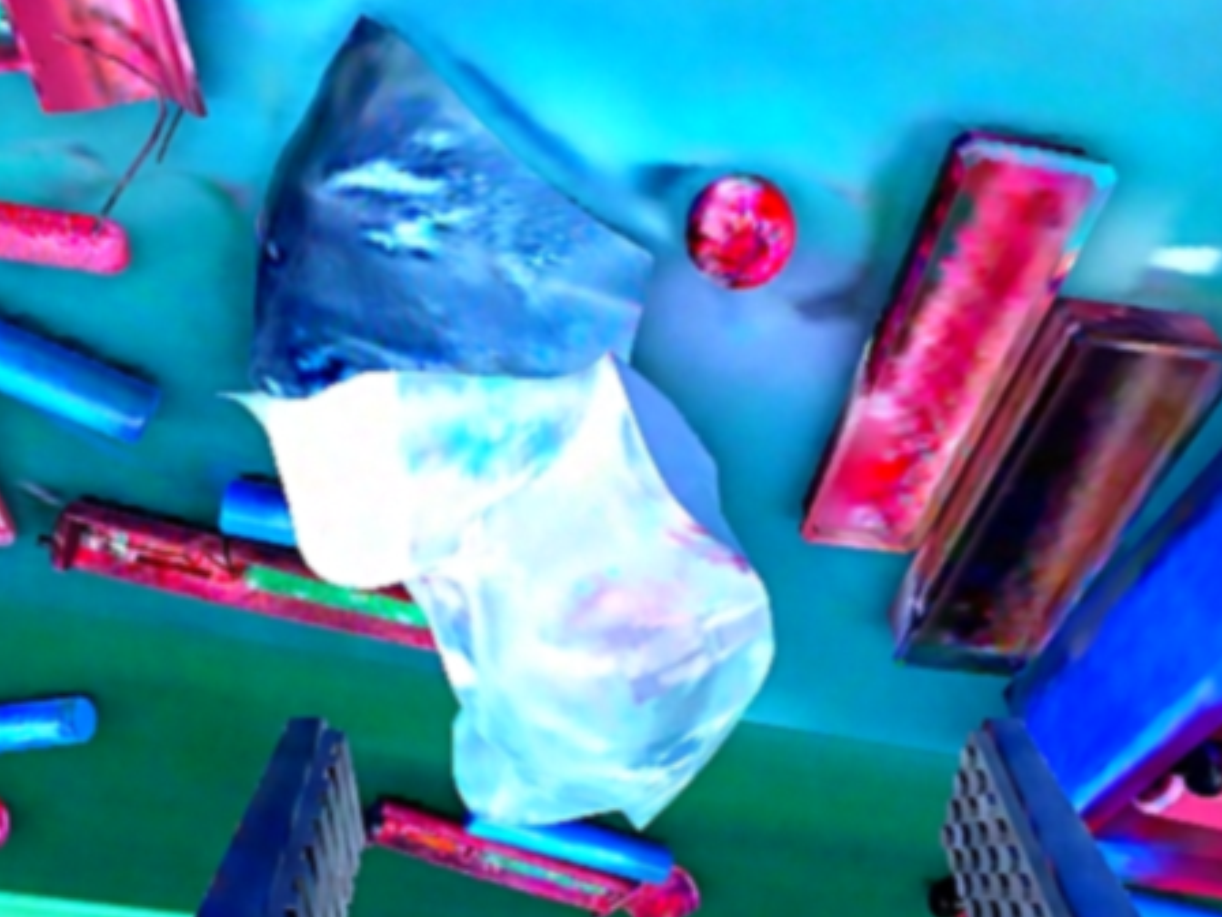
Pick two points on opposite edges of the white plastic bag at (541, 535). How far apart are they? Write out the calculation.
True size ≈ 12.8 cm
Edge pixels: (424, 613), (695, 435)
Size in pixels = √((695 - 424)² + (613 - 435)²) = 324 px
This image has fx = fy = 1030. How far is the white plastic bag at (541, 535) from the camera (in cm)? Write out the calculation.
Distance = focal length · true size / size in pixels = 1030 · 12.8 / 324 = 40.7 cm
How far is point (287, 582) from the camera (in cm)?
49.1
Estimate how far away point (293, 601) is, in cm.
50.0
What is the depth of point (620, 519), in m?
0.37
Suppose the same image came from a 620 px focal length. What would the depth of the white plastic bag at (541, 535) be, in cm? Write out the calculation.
Distance = focal length · true size / size in pixels = 620 · 12.8 / 324 = 24.5 cm
